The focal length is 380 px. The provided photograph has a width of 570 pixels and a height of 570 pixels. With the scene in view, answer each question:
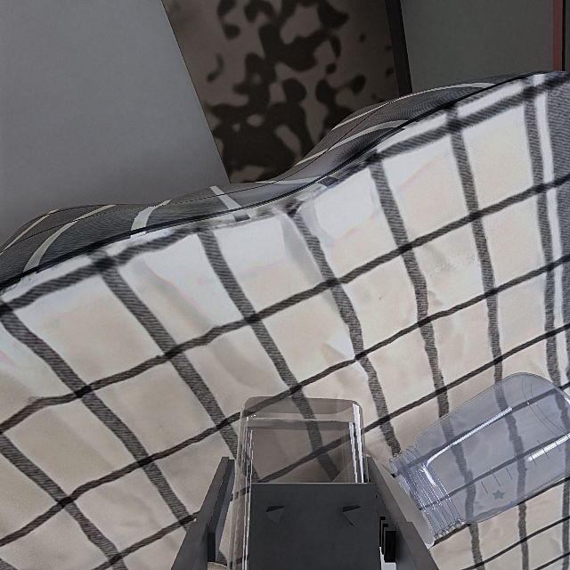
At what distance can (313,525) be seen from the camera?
0.264 feet

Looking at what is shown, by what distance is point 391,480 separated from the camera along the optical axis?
0.293m

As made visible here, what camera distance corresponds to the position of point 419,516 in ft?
0.898

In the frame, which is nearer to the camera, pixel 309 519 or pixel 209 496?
pixel 309 519

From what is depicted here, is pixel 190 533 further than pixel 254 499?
Yes

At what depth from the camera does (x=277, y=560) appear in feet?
0.257

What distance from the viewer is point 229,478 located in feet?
0.573

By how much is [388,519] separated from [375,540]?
0.257 feet

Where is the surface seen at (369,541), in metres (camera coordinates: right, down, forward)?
(0.017, 0.053, 0.080)

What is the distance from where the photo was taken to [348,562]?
0.078 metres

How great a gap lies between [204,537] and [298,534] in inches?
2.84

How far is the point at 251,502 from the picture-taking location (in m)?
0.082

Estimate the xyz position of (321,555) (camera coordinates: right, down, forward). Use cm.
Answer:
(0.7, 5.5, 7.9)

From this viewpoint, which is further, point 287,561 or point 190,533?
point 190,533

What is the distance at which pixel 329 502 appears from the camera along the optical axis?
8.2 centimetres

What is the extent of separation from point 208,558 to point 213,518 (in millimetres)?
12
